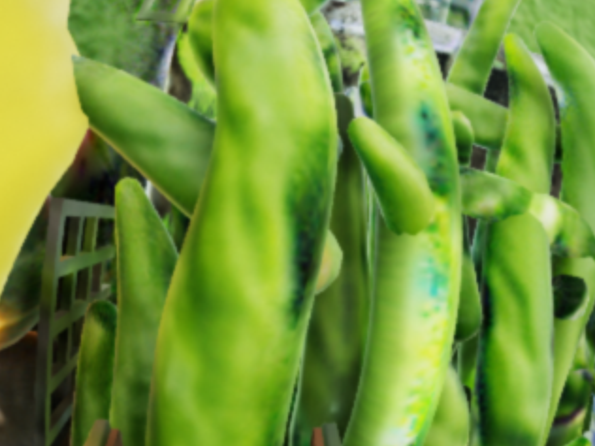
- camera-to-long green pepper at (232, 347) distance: 0.09 m
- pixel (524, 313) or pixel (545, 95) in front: Pixel (524, 313)
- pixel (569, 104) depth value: 0.15 m
